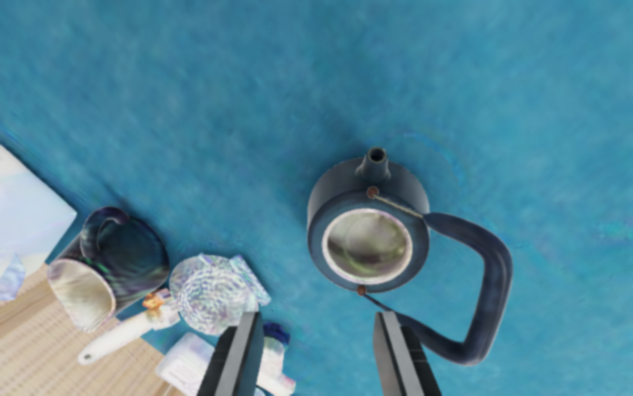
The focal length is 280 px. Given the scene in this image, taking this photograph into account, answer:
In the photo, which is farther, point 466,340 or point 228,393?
point 466,340

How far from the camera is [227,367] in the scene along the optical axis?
88 millimetres

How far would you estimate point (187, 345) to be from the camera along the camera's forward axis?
1.042 feet

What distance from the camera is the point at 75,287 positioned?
26.4cm

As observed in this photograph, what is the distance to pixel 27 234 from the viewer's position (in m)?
0.244

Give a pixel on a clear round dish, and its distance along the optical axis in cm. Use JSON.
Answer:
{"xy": [203, 283], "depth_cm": 25.9}

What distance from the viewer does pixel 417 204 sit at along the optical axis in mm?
179

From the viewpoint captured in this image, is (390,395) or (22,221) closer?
(390,395)

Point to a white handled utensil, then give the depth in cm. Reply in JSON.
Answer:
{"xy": [167, 312], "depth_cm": 27.9}

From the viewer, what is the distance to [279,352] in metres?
0.277

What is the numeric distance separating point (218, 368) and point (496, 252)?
0.117 metres

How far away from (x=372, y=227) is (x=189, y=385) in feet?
0.954

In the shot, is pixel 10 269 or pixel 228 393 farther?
pixel 10 269

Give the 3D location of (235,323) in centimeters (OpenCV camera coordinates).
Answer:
(-7.9, 12.3, 27.1)

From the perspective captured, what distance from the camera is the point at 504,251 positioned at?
117 mm

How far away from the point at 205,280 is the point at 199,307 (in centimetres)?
2.6

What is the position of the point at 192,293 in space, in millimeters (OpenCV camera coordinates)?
(-117, 90, 261)

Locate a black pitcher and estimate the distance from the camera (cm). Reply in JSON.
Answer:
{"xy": [140, 264], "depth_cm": 25.5}

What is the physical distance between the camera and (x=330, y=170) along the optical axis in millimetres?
214

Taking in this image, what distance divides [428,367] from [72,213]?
1.119 ft

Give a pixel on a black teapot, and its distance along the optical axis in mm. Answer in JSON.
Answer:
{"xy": [385, 213], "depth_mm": 171}
